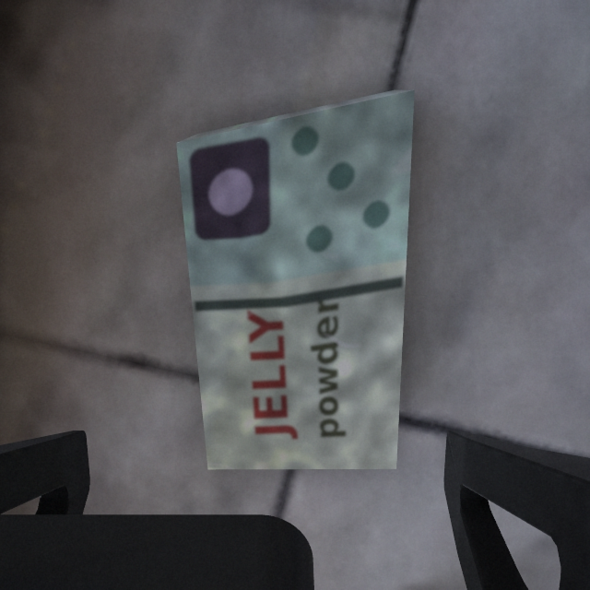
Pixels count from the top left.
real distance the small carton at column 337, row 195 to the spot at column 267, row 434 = 3 in
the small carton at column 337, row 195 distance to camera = 8 in
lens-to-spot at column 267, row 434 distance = 8 in
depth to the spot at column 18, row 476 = 5 in
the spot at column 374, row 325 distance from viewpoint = 8 in
